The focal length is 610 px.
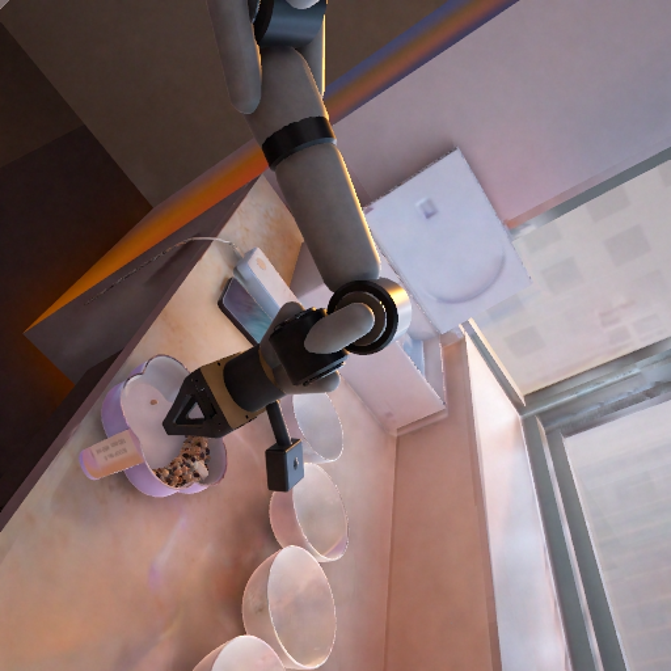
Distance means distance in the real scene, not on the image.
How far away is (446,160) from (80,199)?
124.0 centimetres

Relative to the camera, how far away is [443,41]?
3.669 ft

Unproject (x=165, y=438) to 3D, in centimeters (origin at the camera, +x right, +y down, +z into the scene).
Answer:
(-17.7, 10.8, 63.6)

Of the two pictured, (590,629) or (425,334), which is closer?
(590,629)

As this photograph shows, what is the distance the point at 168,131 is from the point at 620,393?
157.6 centimetres

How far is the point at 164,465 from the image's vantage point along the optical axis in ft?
2.02

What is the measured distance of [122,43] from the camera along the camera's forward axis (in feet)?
6.17

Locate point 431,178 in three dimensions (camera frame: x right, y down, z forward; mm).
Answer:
(174, -284, 1101)

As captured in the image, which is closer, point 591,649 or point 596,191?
point 591,649

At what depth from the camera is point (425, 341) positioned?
4.238ft

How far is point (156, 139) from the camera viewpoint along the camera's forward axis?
6.653ft

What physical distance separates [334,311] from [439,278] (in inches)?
28.75

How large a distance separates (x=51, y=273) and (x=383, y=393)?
102.9 cm

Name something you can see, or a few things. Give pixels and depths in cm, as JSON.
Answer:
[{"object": "small white bowl", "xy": [300, 608], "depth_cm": 67.7}, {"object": "white charging cable", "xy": [239, 253], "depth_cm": 91.7}, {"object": "flower-shaped bowl", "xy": [127, 410], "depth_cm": 60.7}, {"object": "smartphone", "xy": [233, 304], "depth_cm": 85.2}]

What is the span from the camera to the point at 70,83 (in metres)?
1.96

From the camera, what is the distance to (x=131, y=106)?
6.496ft

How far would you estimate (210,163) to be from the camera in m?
2.05

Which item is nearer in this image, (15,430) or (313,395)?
(313,395)
